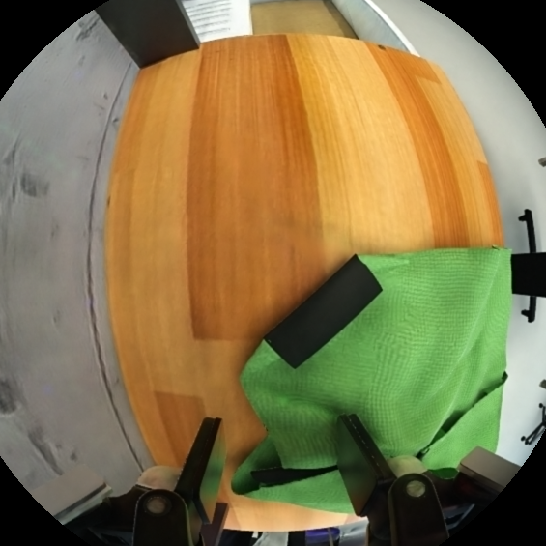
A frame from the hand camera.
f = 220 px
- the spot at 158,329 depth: 0.09 m
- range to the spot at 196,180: 0.09 m
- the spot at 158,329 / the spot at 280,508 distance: 0.16 m
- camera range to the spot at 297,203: 0.09 m
